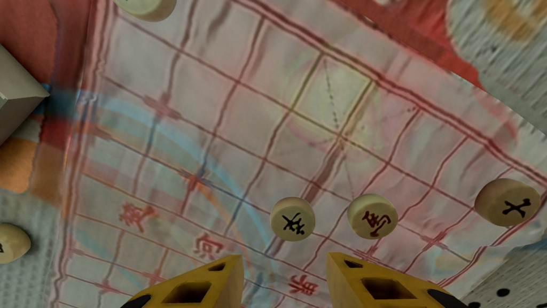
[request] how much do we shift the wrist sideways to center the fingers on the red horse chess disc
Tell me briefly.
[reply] Estimate: 5 centimeters to the right.
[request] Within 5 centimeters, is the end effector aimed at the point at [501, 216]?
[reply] no
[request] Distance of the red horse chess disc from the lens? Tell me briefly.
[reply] Somewhere near 11 centimeters.
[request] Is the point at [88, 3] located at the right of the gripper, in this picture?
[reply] no
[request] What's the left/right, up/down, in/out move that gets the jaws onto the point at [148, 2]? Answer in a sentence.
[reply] That's 5 centimeters to the left, 10 centimeters up and 3 centimeters forward.
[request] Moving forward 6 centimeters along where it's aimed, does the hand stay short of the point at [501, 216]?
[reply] no
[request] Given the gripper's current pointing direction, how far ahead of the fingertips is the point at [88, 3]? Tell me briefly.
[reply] Roughly 4 centimeters.
